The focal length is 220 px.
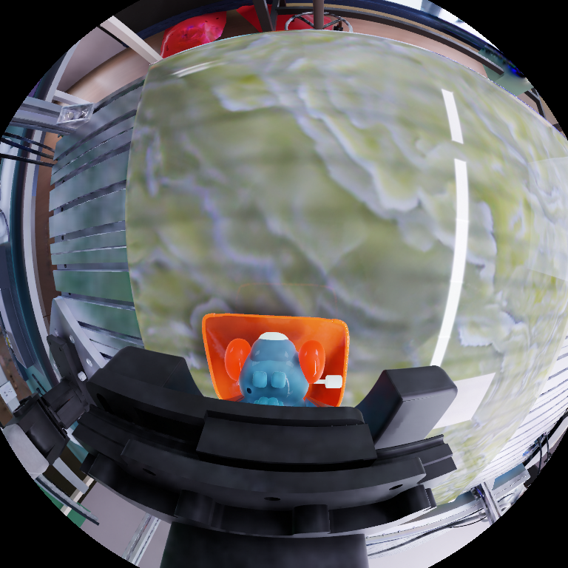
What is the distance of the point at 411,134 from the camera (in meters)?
0.118

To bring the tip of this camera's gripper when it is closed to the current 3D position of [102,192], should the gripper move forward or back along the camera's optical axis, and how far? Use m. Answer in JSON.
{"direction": "forward", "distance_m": 0.026}

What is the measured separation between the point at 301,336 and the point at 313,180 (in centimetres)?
10.3

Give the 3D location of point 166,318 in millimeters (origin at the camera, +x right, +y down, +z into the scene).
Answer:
(-108, 31, 179)

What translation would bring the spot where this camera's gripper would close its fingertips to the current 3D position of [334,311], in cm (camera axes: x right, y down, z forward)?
(4.3, -6.3, 1.6)

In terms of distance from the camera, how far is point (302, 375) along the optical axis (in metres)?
0.100

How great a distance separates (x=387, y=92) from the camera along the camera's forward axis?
11.0 centimetres

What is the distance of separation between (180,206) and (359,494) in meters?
0.186

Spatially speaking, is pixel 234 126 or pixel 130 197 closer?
pixel 234 126

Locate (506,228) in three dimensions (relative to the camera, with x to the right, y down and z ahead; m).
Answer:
(0.201, -0.050, 0.120)

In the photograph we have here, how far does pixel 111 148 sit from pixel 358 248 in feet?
0.847

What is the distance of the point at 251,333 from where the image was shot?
135 mm

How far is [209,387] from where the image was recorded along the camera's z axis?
19.3 centimetres

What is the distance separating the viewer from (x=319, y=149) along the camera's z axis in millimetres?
131

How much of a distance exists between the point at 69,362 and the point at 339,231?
14.49 inches

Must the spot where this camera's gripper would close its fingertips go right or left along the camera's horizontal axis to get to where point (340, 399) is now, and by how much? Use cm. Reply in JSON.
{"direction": "right", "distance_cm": 4.8}

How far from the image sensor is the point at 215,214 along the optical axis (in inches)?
5.94

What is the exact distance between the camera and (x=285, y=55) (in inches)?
4.34

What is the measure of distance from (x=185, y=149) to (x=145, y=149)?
0.047m

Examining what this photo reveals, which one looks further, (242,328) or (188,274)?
(188,274)

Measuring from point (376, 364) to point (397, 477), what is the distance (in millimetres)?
162

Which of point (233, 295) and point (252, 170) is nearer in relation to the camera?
point (252, 170)

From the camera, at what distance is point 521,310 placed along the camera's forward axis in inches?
5.26

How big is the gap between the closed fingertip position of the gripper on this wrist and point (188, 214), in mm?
153

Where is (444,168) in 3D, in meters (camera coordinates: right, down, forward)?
(0.123, -0.089, 0.120)
